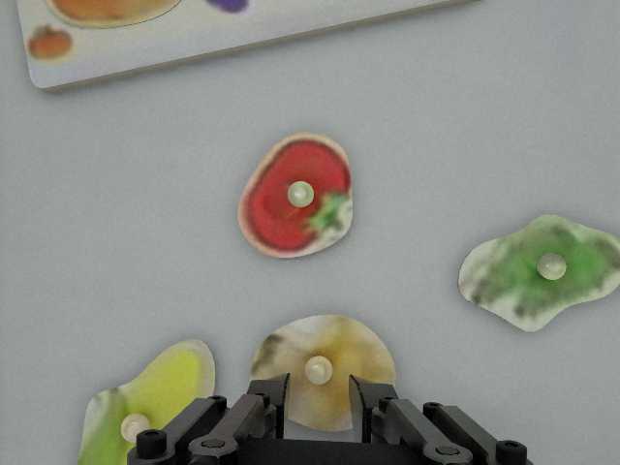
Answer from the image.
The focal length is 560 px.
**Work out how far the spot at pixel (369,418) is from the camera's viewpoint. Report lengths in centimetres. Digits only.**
17.5

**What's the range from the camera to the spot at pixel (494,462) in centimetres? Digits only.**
12.0

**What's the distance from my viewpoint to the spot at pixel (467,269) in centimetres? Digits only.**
25.2

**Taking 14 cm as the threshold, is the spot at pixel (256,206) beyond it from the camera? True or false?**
True

